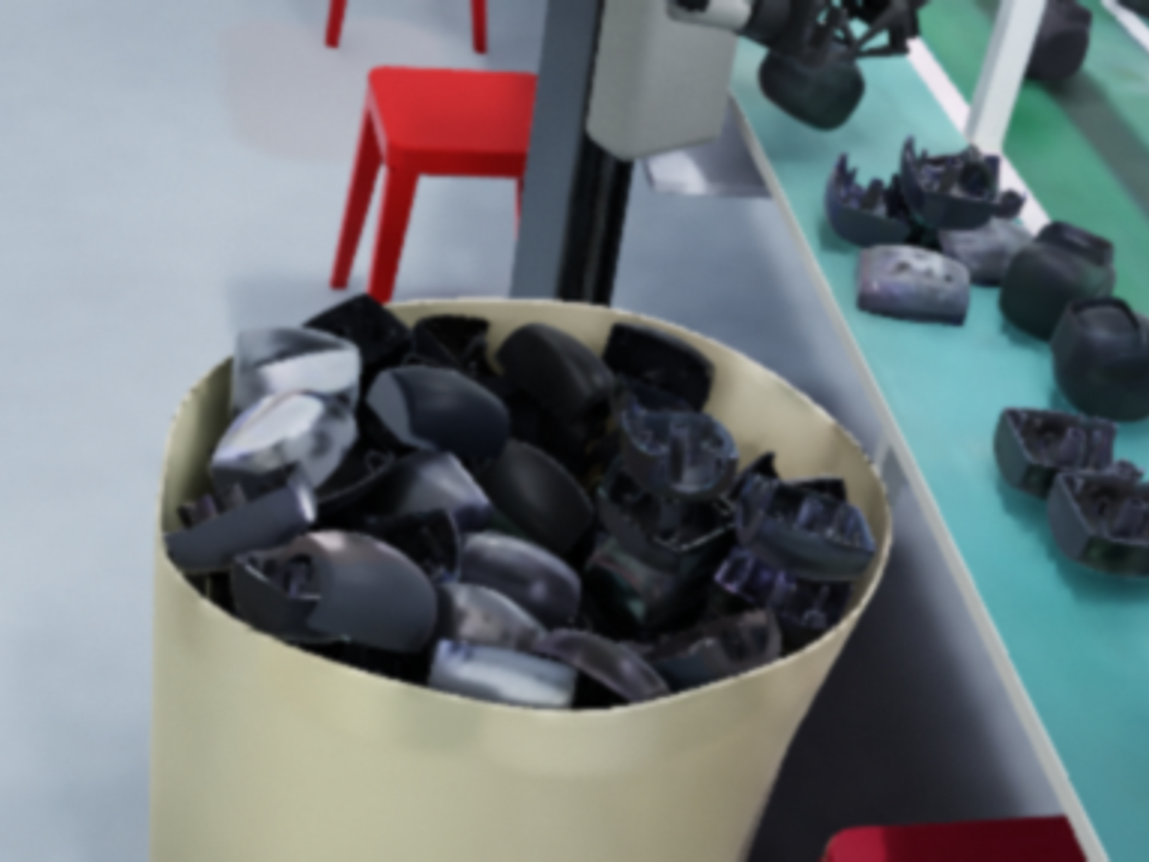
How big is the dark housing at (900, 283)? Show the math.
Physical span ≈ 12.6 cm
Endpoints: (853, 279), (968, 289)
Span in pixels = √((968 - 853)² + (289 - 279)²) = 115 px
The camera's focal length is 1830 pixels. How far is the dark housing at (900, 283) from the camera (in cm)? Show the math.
Depth = focal length · physical span / span in pixels = 1830 · 12.6 / 115 = 200.5 cm
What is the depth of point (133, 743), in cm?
223.4
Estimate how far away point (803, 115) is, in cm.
223.2
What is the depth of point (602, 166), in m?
2.41
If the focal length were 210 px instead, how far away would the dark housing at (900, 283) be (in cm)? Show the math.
Depth = focal length · physical span / span in pixels = 210 · 12.6 / 115 = 23.0 cm
